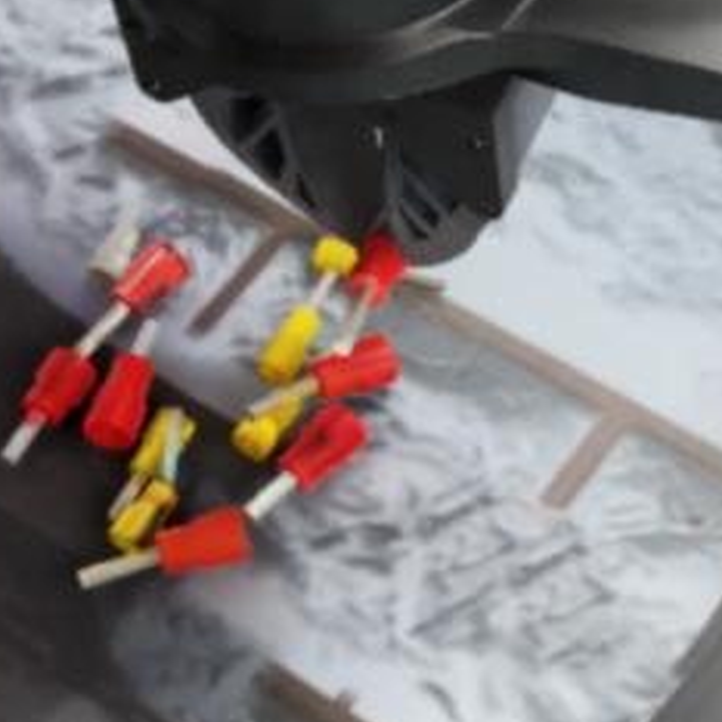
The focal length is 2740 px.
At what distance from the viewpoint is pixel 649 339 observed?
55.6 centimetres

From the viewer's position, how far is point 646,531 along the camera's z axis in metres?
0.53

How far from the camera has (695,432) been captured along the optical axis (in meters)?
0.54

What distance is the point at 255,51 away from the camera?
0.42m

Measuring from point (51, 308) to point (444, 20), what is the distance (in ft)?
0.57

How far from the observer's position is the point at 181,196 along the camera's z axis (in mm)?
583

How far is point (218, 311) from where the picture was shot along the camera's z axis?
1.856 feet

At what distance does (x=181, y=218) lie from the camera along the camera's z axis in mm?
580

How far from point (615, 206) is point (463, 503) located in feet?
0.26

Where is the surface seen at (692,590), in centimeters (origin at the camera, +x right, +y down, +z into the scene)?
(6.3, 4.3, 52.4)

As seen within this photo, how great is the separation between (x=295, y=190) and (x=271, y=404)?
49 mm

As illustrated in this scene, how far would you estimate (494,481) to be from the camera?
54.0 centimetres

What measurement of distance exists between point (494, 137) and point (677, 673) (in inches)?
4.96

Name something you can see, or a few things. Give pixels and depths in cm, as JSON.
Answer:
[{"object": "yellow ferrule", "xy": [271, 364], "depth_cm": 54.8}, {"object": "red ferrule", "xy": [370, 280], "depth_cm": 51.6}]

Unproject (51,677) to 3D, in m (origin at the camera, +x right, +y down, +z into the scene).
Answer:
(-0.059, 0.060, 0.521)
